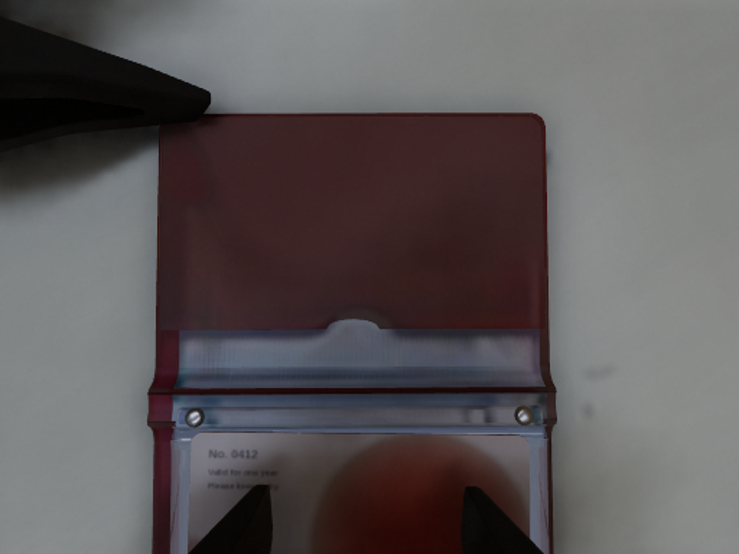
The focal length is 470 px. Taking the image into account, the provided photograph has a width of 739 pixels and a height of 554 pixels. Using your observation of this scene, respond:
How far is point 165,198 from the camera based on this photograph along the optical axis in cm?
12.9

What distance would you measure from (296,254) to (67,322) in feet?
0.219

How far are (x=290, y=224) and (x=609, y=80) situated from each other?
10.0 centimetres

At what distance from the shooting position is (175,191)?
0.129 meters

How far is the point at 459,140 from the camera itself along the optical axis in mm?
130

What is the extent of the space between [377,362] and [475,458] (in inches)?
1.36

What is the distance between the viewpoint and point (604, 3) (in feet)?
0.448

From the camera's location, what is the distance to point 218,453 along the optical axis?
0.119 meters

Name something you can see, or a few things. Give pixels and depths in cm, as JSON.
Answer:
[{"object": "red card holder", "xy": [334, 230], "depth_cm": 12.9}]

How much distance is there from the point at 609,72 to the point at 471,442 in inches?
4.35

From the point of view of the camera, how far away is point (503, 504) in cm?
11.9

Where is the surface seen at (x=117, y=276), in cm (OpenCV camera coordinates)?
(-7.0, 0.0, 13.2)

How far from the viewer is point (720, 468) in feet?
0.430

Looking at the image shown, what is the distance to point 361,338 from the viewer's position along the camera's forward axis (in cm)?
12.8

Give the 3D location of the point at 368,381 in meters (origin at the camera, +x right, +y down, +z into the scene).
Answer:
(0.000, 0.028, 0.126)
